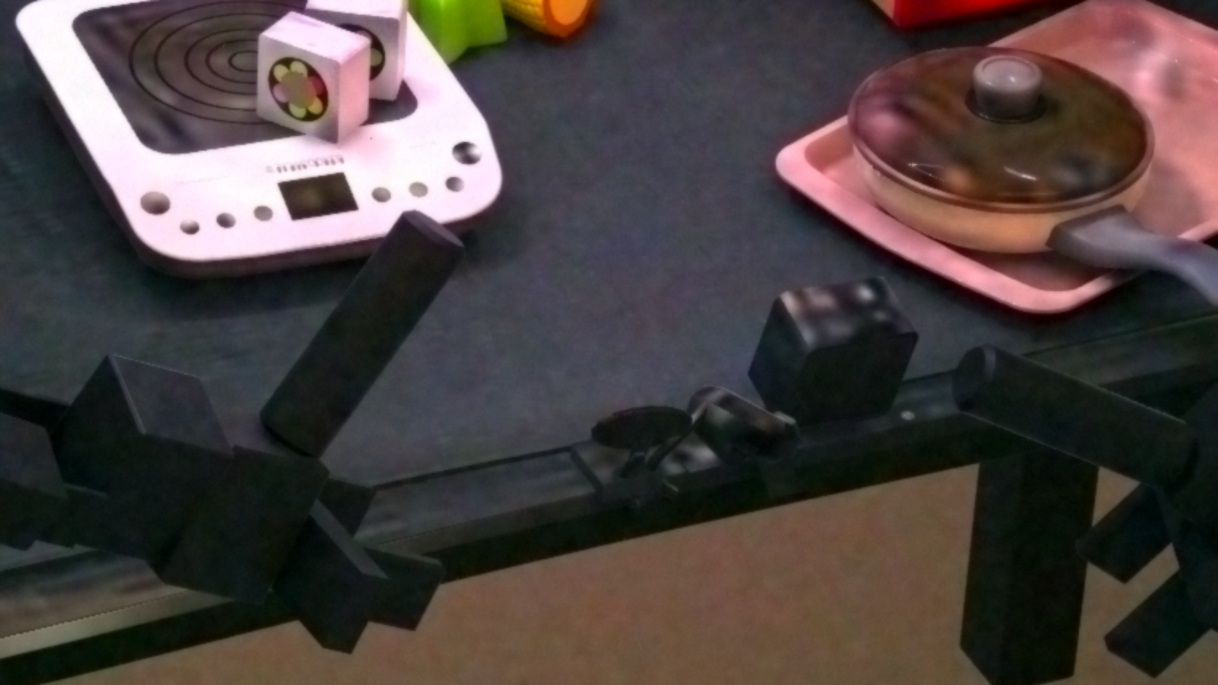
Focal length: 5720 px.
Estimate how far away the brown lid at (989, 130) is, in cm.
223.9
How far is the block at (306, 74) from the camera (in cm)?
220.0
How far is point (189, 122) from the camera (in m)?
2.21
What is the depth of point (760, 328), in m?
2.17
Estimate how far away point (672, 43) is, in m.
2.35
